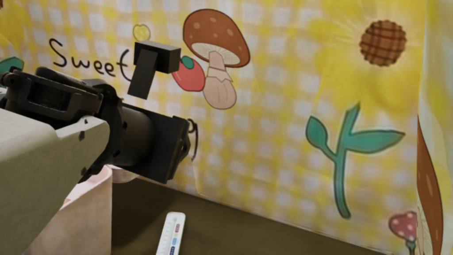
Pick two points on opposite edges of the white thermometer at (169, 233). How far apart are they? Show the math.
Real span ≈ 3.0 cm
Edge pixels: (162, 232), (181, 236)
Span in pixels = √((181 − 162)² + (236 − 232)²) = 19 px
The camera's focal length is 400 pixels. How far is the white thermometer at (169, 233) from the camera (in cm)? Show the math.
Depth = focal length × real span / span in pixels = 400 × 3.0 / 19 = 63.2 cm
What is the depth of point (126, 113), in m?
0.361
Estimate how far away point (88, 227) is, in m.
0.469
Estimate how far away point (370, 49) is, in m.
0.519
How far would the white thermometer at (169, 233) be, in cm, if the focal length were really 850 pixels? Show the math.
Depth = focal length × real span / span in pixels = 850 × 3.0 / 19 = 134.2 cm
